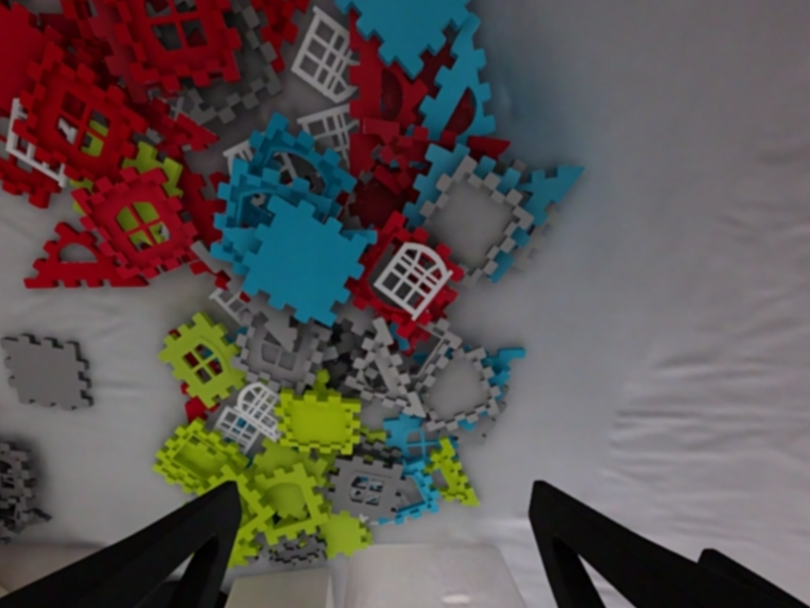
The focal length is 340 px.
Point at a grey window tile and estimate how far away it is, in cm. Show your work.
Location: (345, 503)
Edge pixels: (330, 480), (400, 494)
Span in pixels = √((400 - 330)² + (494 - 480)²) = 71 px
True span ≈ 5.2 cm
Depth = focal length · true span / span in pixels = 340 · 5.2 / 71 = 24.9 cm
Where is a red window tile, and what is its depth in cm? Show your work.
Location: (97, 206)
Edge pixels: (103, 238), (184, 203)
Span in pixels = √((184 - 103)² + (238 - 203)²) = 88 px
True span ≈ 4.9 cm
Depth = focal length · true span / span in pixels = 340 · 4.9 / 88 = 18.9 cm
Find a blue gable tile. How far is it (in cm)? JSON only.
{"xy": [444, 98], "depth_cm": 17.1}
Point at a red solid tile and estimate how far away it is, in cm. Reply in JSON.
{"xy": [7, 51], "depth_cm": 16.6}
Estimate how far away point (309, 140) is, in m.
0.166
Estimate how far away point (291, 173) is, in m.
0.182
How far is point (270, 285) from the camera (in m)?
0.173
